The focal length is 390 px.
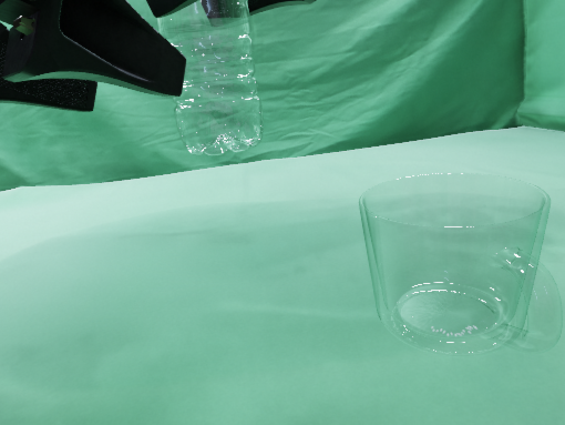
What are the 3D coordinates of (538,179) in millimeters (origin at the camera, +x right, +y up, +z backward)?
(289, 38, -442)

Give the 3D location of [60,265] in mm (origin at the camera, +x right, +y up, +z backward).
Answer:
(-217, -52, -383)

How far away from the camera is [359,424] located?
170 millimetres

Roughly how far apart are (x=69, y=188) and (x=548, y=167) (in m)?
0.753

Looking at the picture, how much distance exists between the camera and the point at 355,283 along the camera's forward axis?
0.920 feet

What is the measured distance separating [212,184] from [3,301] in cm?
33.6

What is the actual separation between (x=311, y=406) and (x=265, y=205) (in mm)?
315

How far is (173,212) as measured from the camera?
19.78 inches

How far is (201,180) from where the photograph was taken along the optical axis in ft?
2.149

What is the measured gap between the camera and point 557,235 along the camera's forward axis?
309mm

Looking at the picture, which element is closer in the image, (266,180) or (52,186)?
(266,180)

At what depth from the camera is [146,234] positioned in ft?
1.429

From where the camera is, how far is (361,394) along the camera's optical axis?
0.185 meters

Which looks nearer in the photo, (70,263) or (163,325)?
(163,325)

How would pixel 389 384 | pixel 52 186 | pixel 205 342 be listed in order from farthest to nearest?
1. pixel 52 186
2. pixel 205 342
3. pixel 389 384

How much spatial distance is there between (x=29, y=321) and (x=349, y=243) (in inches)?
10.13

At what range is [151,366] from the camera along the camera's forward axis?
0.223 metres

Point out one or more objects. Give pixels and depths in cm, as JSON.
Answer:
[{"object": "clear glass", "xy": [448, 279], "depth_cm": 17.6}]
